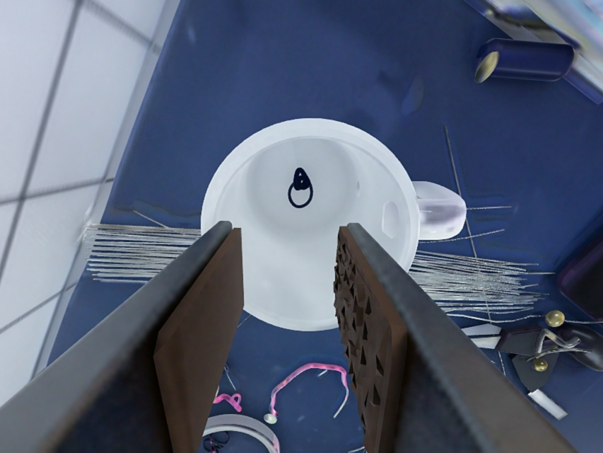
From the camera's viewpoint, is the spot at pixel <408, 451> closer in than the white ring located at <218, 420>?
Yes.
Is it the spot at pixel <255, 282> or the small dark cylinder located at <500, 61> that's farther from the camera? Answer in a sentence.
For the spot at pixel <255, 282> versus the small dark cylinder located at <500, 61>, the deeper object is the small dark cylinder located at <500, 61>.
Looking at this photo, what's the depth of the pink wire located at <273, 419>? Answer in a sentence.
The distance between the camera and the pink wire located at <273, 419> comes out to 0.263 meters.
